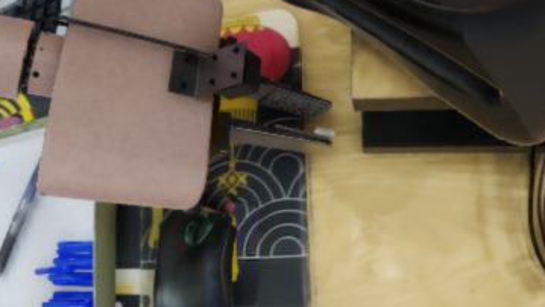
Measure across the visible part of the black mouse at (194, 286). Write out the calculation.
Actual span ≈ 5.9 cm
Edges: (153, 286), (232, 286)
Span in pixels = 232 − 153 = 79 px
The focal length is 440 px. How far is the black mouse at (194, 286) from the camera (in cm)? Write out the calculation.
Depth = focal length × actual span ÷ span in pixels = 440 × 5.9 ÷ 79 = 32.9 cm
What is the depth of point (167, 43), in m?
0.23
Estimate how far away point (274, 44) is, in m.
0.36
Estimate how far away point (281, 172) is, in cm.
34.5
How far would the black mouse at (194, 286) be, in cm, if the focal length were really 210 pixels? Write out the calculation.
Depth = focal length × actual span ÷ span in pixels = 210 × 5.9 ÷ 79 = 15.7 cm
